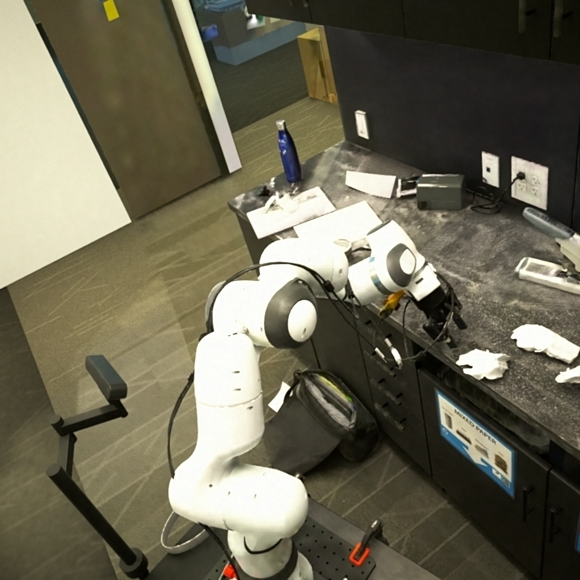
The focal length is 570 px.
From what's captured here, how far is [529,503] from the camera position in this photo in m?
1.531

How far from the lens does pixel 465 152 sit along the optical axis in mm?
1965

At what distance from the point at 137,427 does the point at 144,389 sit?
0.811 ft

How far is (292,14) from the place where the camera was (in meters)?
1.843

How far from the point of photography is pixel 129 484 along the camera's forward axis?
2489mm

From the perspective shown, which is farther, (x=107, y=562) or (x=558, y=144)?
(x=107, y=562)

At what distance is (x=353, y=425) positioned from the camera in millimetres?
2188

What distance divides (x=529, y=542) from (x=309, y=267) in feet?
3.969

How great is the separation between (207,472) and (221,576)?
472mm

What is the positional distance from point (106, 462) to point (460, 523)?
5.138 ft

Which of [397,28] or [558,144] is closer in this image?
[397,28]

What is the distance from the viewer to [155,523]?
2.308 meters

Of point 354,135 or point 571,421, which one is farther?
point 354,135

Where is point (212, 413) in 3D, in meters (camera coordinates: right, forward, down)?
(-0.125, 0.914, 0.198)

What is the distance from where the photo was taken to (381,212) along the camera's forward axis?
2071 mm

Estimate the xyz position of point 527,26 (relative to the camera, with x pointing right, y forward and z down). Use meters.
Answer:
(0.479, 1.149, -0.532)

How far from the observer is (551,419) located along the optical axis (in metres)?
1.268
